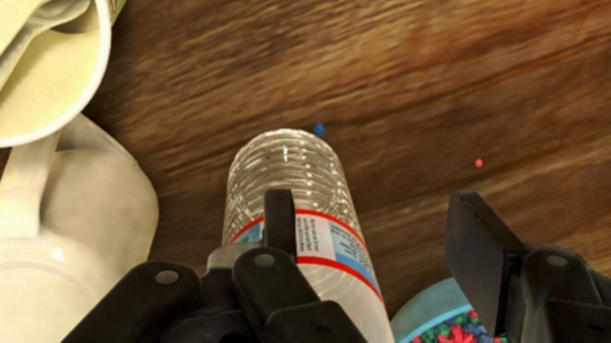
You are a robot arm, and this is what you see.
whats the distance gripper tips -> the point at 19,284
Roughly is fine.
16 centimetres.
Could you estimate how far the point at 371,288 is from the camera? Roughly is fine.
22 centimetres.
To center the gripper on the point at 554,134, go left or right?
Right.
Say the move that gets the fingers lined up with the point at 371,288. Roughly is fine.
Right 1 centimetre, then down 4 centimetres.
How far away along the pointing direction is the point at 554,134 from the gripper fingertips? Roughly is fine.
17 centimetres.
